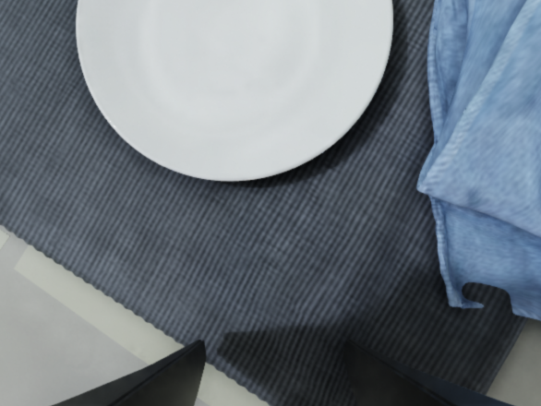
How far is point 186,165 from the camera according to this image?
10.2 centimetres

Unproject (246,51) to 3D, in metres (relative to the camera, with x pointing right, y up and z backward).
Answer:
(-0.011, 0.069, -0.105)

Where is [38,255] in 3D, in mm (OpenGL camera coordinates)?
(-118, -26, -119)

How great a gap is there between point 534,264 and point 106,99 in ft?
0.654

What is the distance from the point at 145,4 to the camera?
0.107 meters

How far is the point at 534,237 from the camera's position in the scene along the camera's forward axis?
0.103 meters

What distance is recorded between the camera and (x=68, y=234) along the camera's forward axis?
116mm

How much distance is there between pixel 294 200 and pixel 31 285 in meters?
0.139

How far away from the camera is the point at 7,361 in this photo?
0.392 ft

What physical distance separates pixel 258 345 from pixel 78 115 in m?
0.143

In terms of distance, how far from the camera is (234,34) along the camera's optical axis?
4.14 inches

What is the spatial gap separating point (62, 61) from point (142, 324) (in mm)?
138

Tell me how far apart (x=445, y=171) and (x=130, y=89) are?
0.442ft

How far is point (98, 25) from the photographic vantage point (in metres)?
0.104

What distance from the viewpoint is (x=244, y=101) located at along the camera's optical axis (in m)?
0.106

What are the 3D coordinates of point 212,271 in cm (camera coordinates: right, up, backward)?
(-2.8, -3.3, -11.3)

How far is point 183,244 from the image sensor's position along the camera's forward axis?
11.4 centimetres

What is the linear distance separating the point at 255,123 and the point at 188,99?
0.108ft
